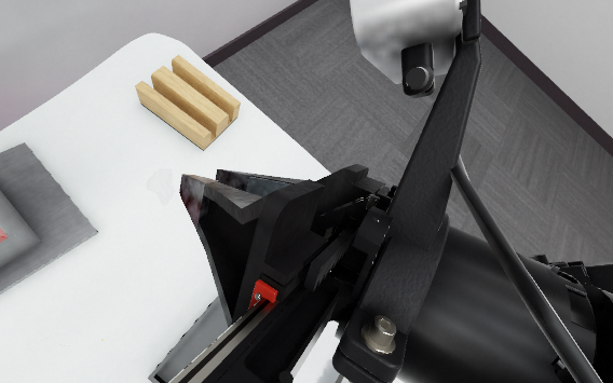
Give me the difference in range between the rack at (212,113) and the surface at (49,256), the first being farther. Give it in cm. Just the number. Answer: 8.2
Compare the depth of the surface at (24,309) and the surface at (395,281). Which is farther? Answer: surface at (24,309)
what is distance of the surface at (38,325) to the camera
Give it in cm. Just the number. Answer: 28.0
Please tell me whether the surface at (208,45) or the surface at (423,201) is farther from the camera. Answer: surface at (208,45)
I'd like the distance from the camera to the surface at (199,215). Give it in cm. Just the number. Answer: 12.1
